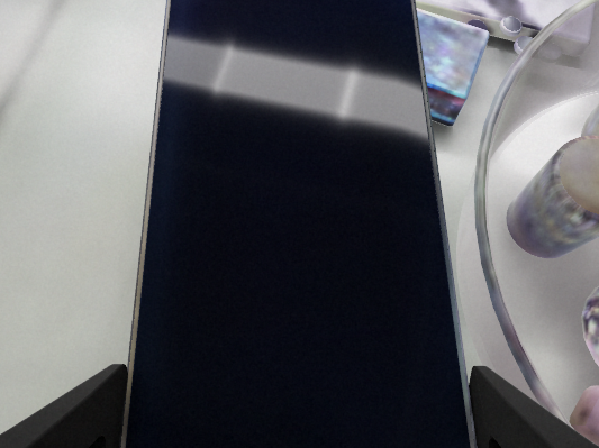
What's the planar correction from the current tool axis to the small cylinder @ column 563, row 192, in cm? -> right: 7.9; up: 2.4
tcp to the small cylinder @ column 563, row 192 along the approach axis, how far
I need it in cm. -> 5.6
